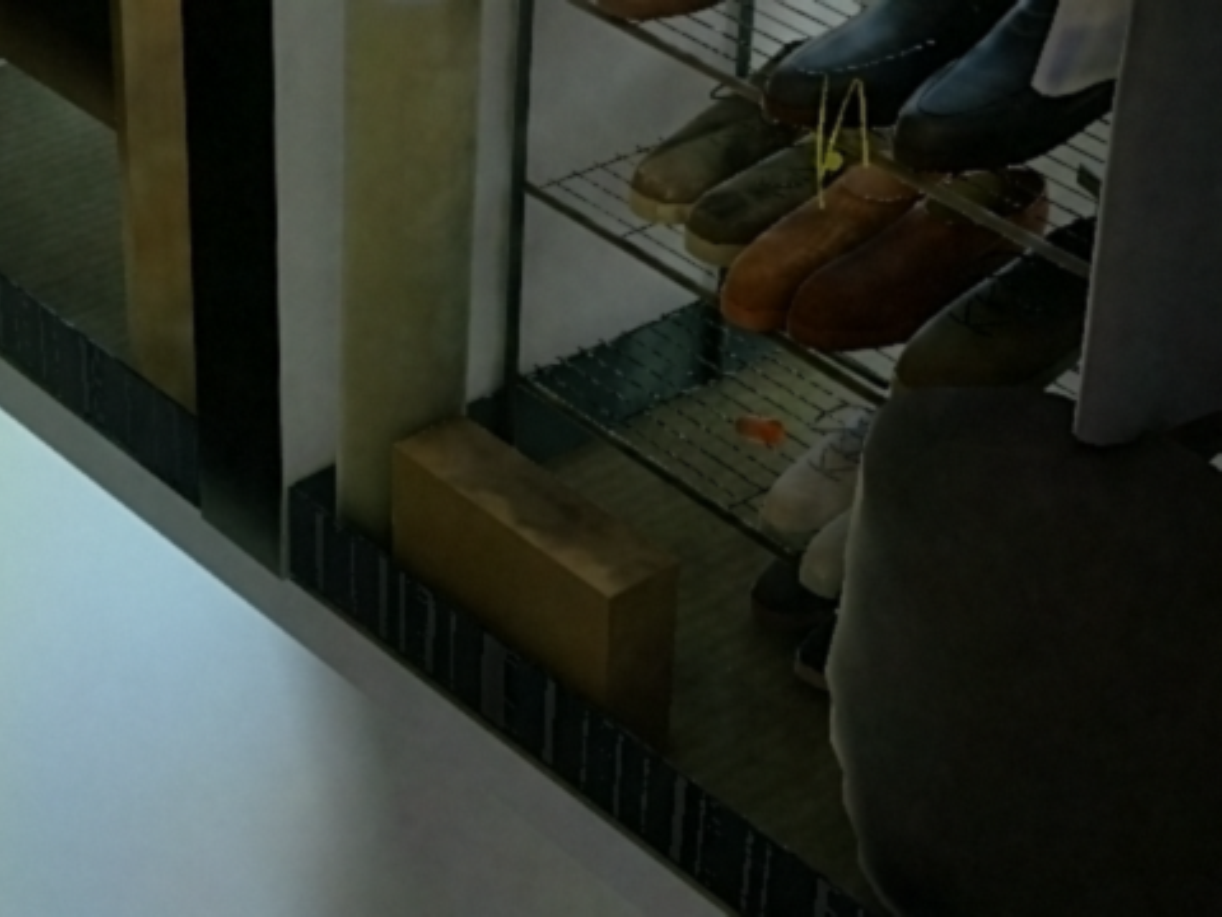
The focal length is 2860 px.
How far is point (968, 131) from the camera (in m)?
2.179
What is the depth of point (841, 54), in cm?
226.0
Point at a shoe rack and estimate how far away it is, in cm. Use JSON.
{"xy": [507, 388], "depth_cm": 271.9}
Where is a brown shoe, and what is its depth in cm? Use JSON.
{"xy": [795, 253], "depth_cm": 240.4}
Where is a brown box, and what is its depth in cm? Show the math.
Pixel: (479, 503)
Edge pixels: (392, 455), (674, 661)
Size in the image = √((674 - 392)² + (661 - 455)²) = 349 px
True size ≈ 30.2 cm
Depth = focal length × true size / size in the image = 2860 × 30.2 / 349 = 247.5 cm
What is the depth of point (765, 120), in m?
2.550
